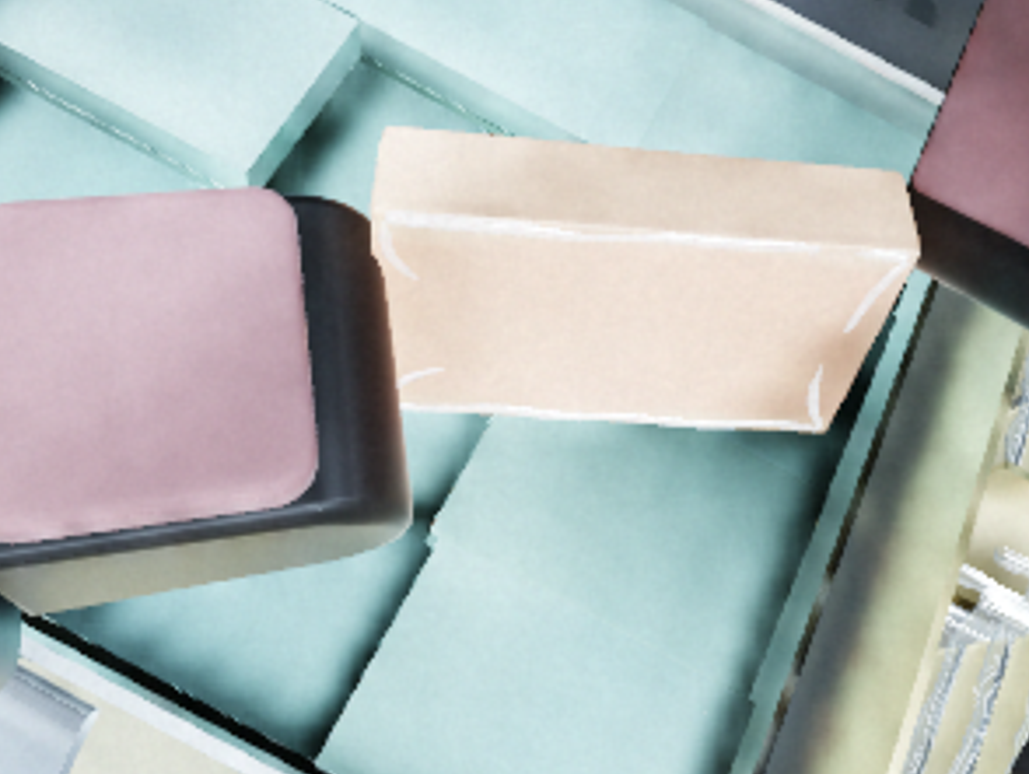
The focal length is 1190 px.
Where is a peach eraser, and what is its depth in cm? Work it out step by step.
Pixel: (701, 250)
Edges: (381, 266), (888, 311)
Span in pixels = sqrt((888 - 381)^2 + (311 - 266)^2) = 509 px
True span: about 4.0 cm
Distance from the camera = focal length * true span / span in pixels = 1190 * 4.0 / 509 = 9.4 cm
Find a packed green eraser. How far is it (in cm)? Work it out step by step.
Pixel: (554, 499)
Edges: (479, 444), (790, 595)
Span in pixels = sqrt((790 - 479)^2 + (595 - 444)^2) = 346 px
True span: about 4.1 cm
Distance from the camera = focal length * true span / span in pixels = 1190 * 4.1 / 346 = 14.1 cm
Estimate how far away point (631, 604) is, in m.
0.138
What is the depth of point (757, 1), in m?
0.163
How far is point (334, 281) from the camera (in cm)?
8.4
